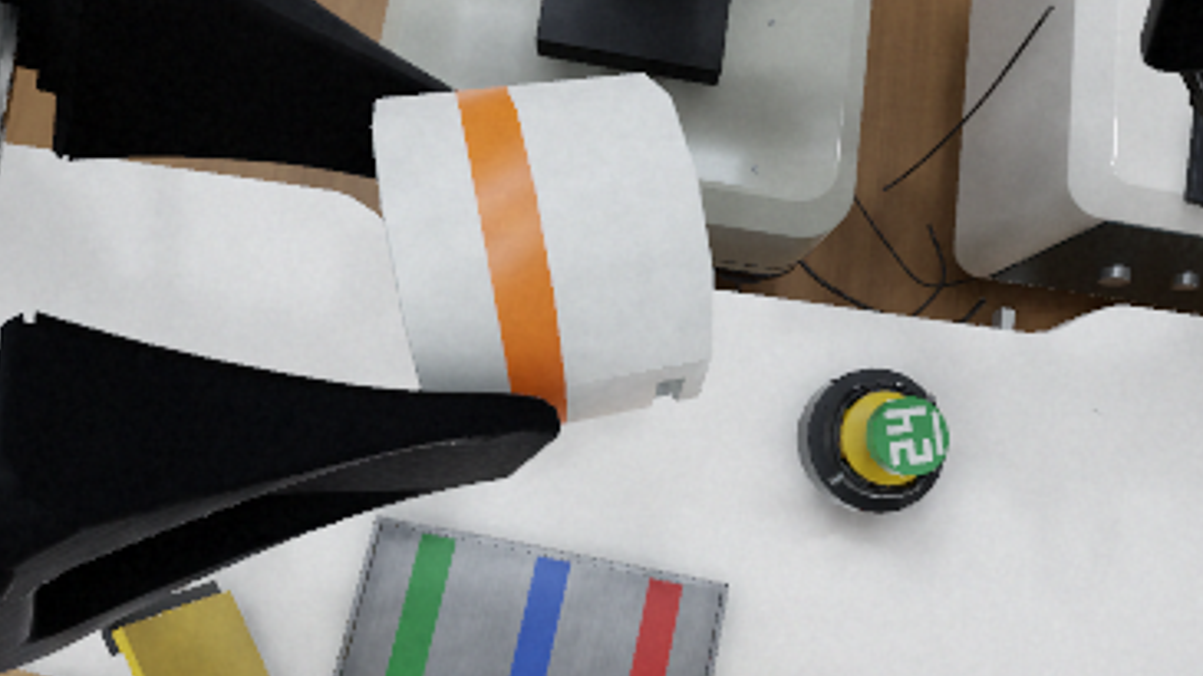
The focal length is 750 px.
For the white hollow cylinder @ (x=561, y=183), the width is 4.8 cm.
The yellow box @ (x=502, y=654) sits 33.5 cm from the camera.
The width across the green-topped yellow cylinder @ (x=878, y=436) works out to 4.7 cm.
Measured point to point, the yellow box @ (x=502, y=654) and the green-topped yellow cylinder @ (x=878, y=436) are 19.2 cm apart.
